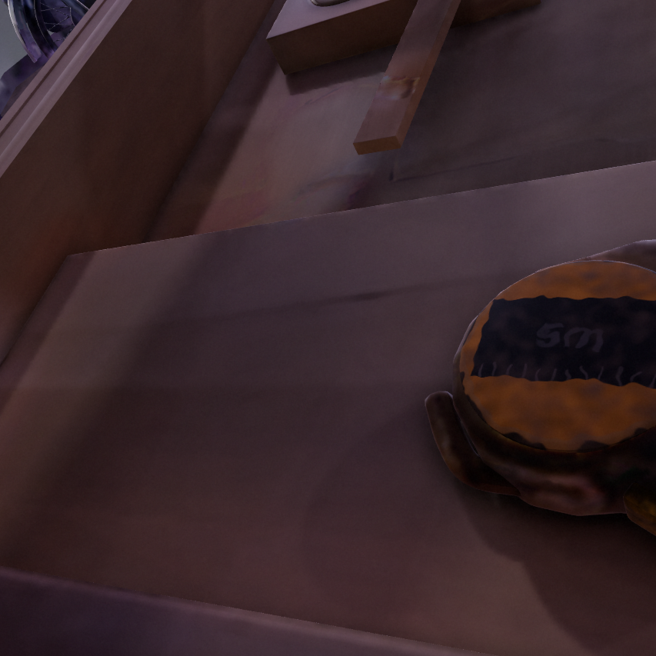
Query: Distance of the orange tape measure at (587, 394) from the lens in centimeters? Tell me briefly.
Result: Depth: 12.9 centimeters.
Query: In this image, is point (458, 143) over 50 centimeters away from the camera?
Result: Nope
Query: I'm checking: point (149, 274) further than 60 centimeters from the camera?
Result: Nope
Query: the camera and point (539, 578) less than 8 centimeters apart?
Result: Nope
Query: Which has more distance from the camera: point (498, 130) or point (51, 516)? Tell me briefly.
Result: Point (498, 130) is farther.
